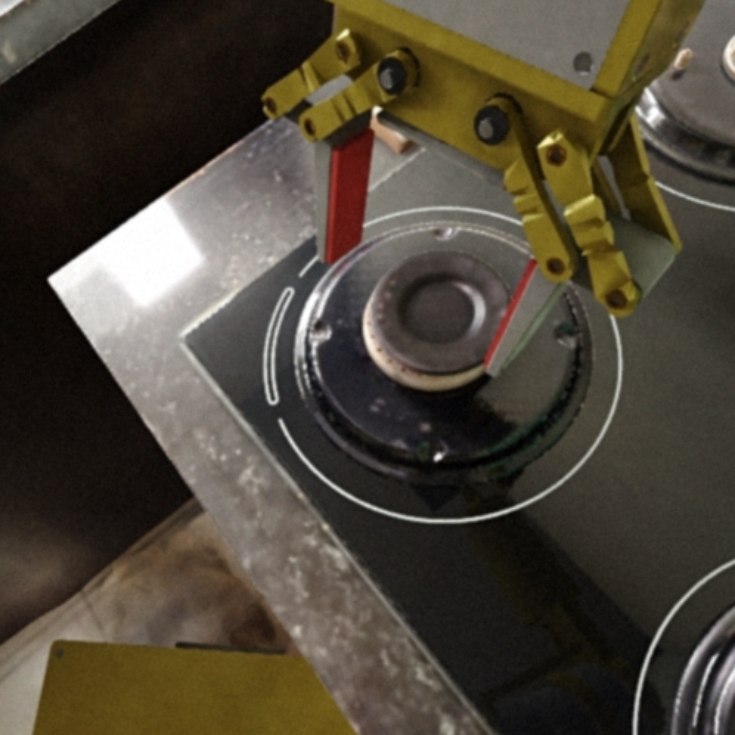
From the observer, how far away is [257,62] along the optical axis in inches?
22.87

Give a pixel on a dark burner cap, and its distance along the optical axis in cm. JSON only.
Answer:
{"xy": [433, 309], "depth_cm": 28.4}

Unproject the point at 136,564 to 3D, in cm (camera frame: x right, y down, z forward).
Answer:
(-49.7, 42.3, 114.1)

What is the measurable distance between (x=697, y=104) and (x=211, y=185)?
0.297m

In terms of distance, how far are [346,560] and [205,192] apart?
0.845 feet

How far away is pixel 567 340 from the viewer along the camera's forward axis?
0.969 feet

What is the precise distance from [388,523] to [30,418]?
58.8 cm

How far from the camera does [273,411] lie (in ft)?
0.998

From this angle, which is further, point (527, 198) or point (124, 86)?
point (124, 86)

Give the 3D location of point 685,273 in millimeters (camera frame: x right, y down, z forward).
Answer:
(169, -49, 316)

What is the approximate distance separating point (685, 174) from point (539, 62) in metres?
0.249

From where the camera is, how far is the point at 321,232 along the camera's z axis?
24.5 centimetres

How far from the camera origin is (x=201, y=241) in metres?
0.361

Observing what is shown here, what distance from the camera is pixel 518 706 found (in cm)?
23.7

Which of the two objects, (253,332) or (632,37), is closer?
(632,37)

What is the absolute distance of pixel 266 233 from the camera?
14.11 inches

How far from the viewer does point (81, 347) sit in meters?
0.656

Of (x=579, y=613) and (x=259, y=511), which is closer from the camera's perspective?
(x=579, y=613)
